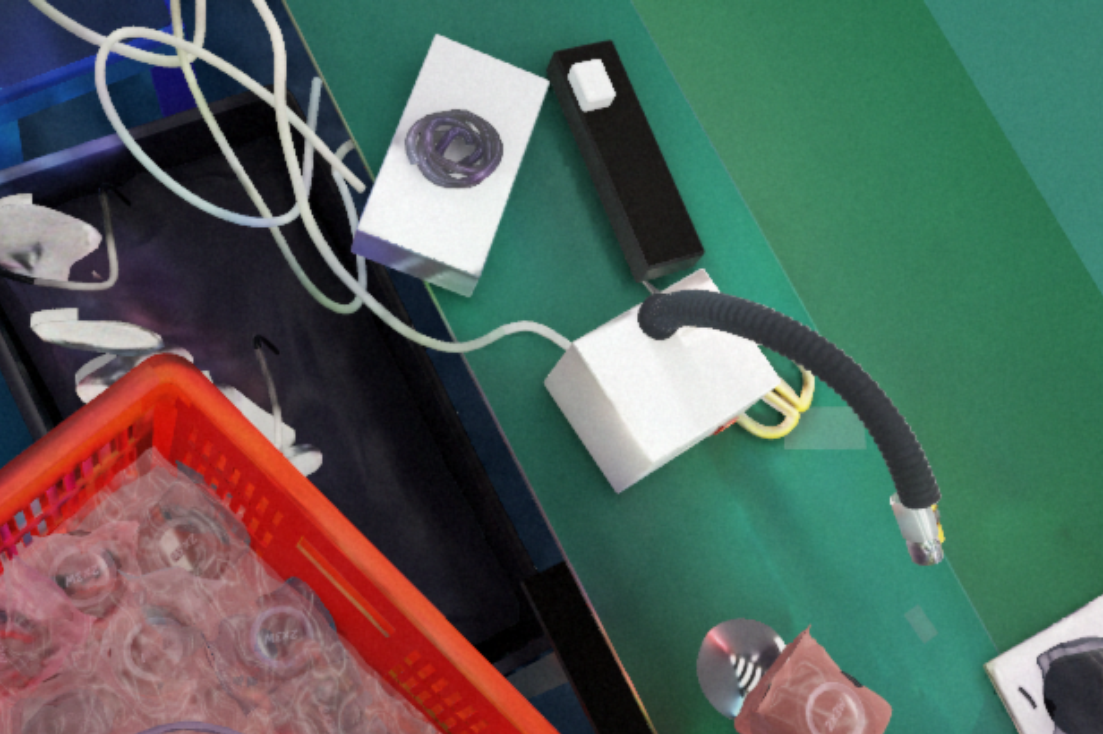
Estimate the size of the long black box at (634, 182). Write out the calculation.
Physical span ≈ 25.6 cm
Edges: (576, 46), (673, 273)
Span in the image = √((673 − 576)² + (273 − 46)²) = 247 px
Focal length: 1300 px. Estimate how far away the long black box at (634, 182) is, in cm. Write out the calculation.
Depth = focal length × physical span ÷ span in the image = 1300 × 25.6 ÷ 247 = 134.7 cm
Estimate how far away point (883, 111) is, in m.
1.45
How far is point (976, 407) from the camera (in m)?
1.36
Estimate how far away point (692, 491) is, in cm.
123.8
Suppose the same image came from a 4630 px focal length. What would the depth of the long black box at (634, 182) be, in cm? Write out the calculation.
Depth = focal length × physical span ÷ span in the image = 4630 × 25.6 ÷ 247 = 479.9 cm
